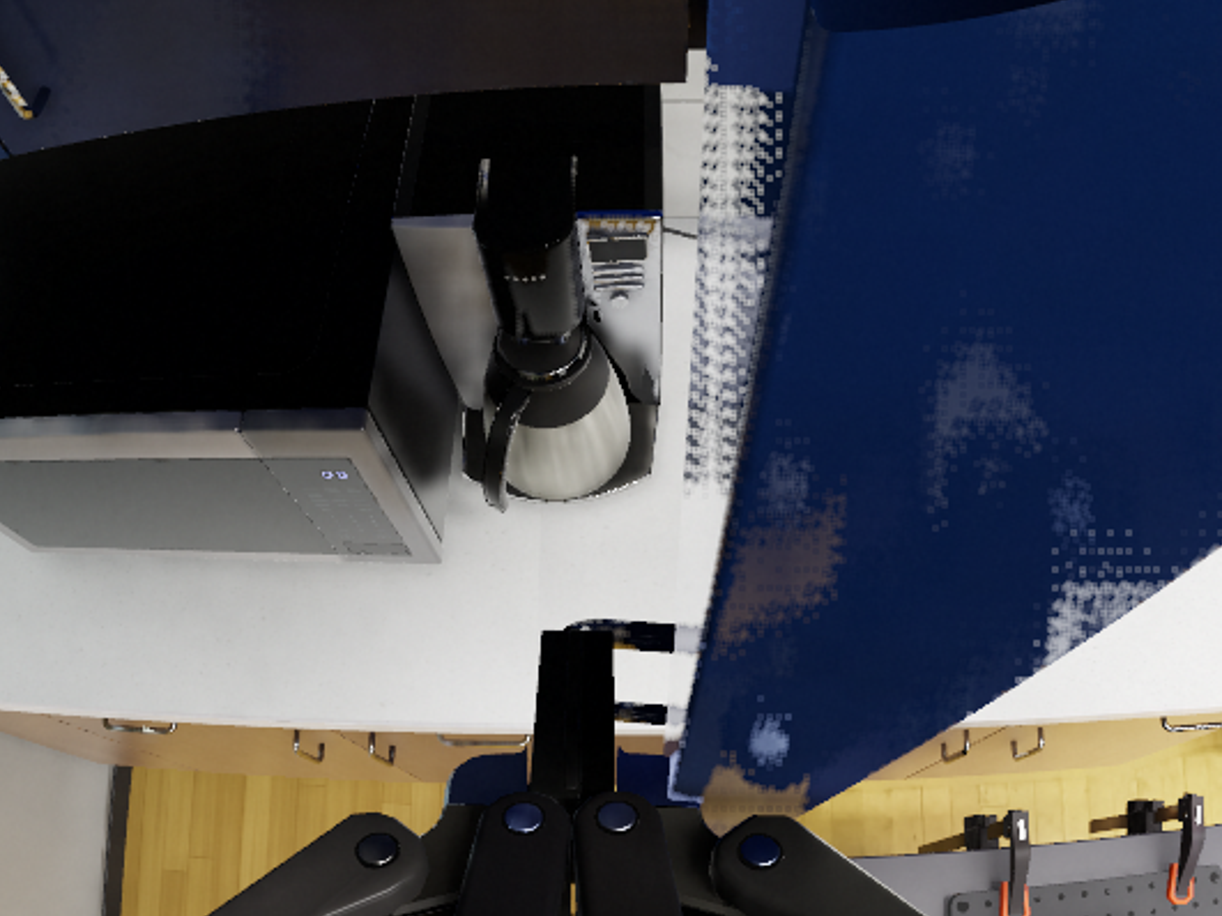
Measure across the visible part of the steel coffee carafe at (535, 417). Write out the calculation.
Real size ≈ 14.1 cm
Opposite edges: (485, 426), (625, 402)
Apparent size = √((625 − 485)² + (426 − 402)²) = 142 px
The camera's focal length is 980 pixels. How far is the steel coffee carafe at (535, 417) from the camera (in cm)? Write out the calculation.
Depth = focal length × real size ÷ apparent size = 980 × 14.1 ÷ 142 = 97.3 cm
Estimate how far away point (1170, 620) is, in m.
0.957
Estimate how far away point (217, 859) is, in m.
1.762
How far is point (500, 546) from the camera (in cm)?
102.6
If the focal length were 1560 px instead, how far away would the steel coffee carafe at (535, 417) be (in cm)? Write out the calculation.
Depth = focal length × real size ÷ apparent size = 1560 × 14.1 ÷ 142 = 154.9 cm
